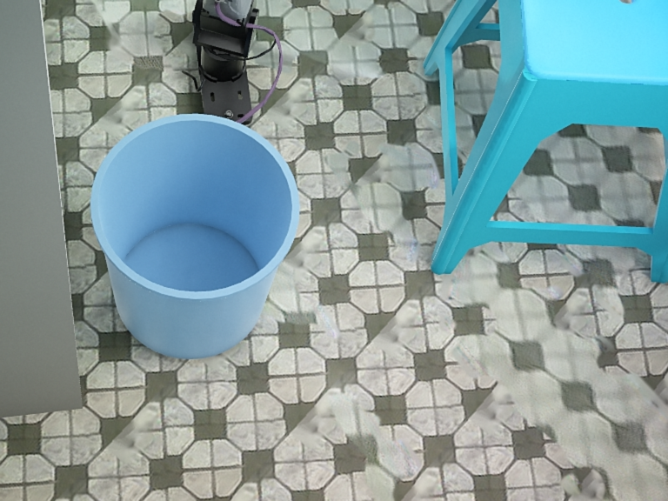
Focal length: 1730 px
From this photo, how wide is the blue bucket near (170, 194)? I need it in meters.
The blue bucket near (170, 194): about 0.26 m.

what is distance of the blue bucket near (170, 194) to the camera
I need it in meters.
2.38 m or so.

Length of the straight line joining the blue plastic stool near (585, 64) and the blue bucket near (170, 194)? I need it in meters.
Estimated: 0.62 m.

